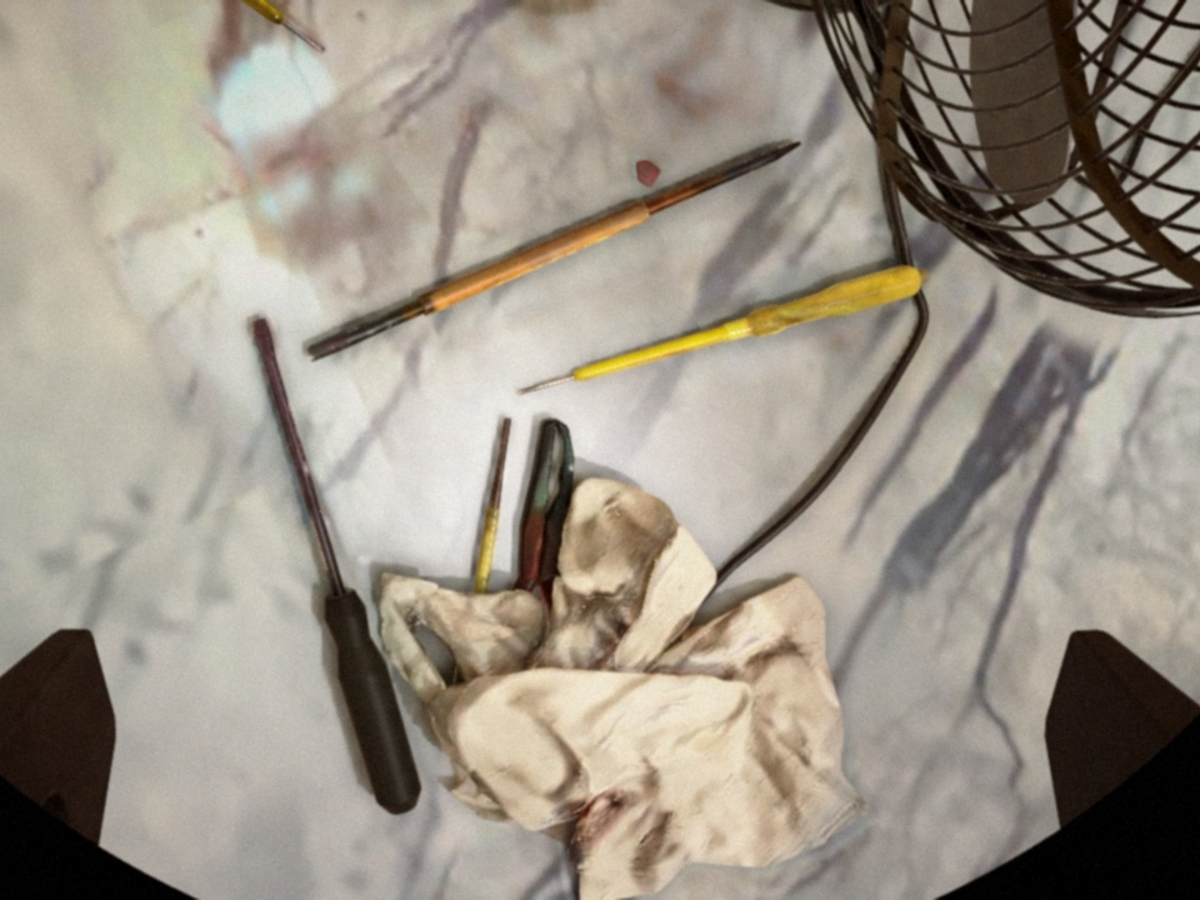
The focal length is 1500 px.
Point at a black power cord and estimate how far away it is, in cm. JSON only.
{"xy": [868, 421], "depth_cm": 83.3}
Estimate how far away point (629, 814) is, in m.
0.80
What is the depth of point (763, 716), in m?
0.83
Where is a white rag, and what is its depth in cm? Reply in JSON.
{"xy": [778, 731], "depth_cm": 84.3}
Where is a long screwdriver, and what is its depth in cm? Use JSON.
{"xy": [393, 746], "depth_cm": 76.1}
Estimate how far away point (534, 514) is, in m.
0.78
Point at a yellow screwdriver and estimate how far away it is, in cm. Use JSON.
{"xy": [775, 321], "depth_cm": 79.5}
